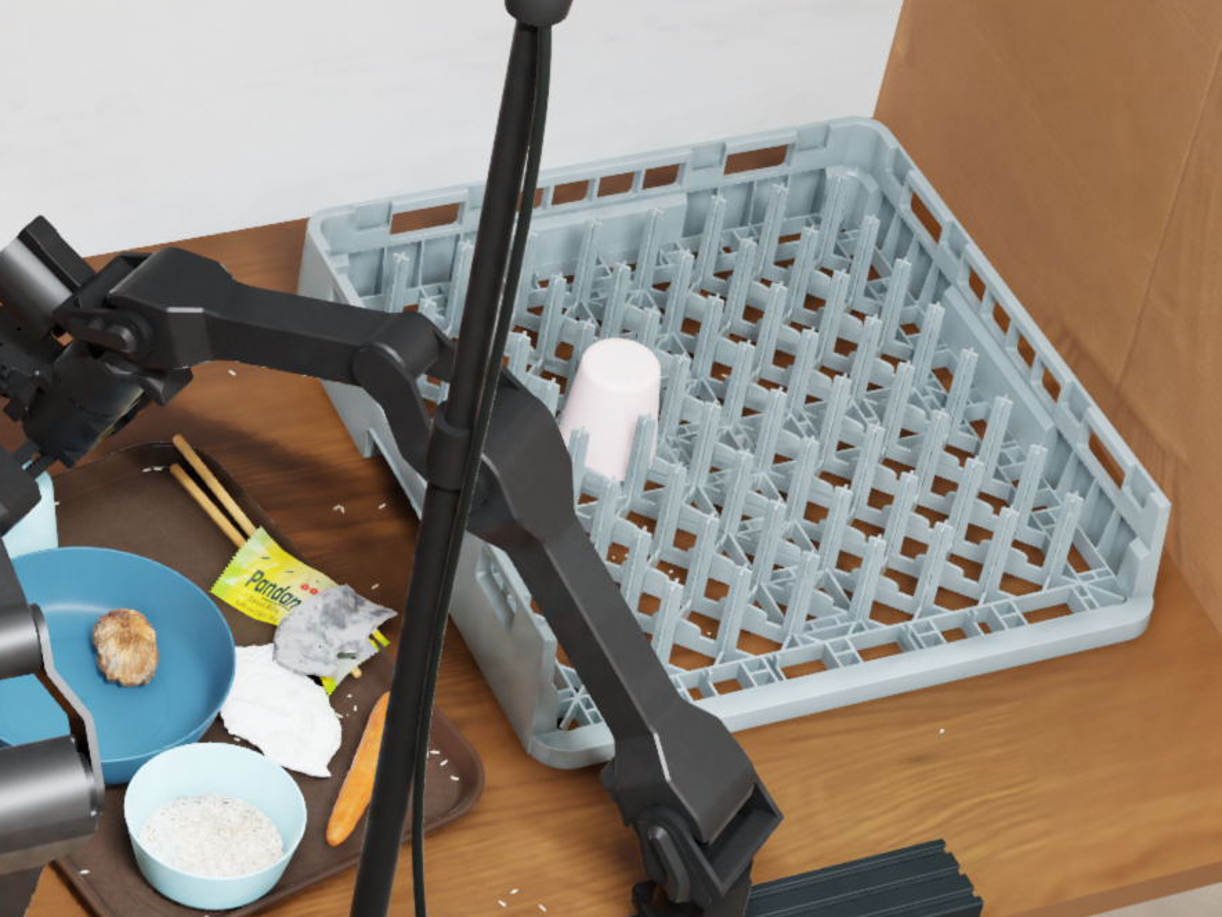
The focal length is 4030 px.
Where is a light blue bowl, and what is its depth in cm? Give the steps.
Pixel: (220, 765)
Edges: (127, 826), (305, 826)
Apparent size = 305 - 127 = 178 px
Real size ≈ 11.7 cm
Depth = focal length · real size / apparent size = 4030 · 11.7 / 178 = 264.9 cm
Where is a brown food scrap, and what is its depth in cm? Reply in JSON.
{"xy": [133, 660], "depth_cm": 274.7}
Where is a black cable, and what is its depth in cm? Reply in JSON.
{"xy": [458, 535], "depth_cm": 220.2}
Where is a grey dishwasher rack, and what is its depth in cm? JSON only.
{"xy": [843, 152], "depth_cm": 317.2}
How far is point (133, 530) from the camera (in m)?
2.88
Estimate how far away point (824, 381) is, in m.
3.04
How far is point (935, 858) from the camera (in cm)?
270.1
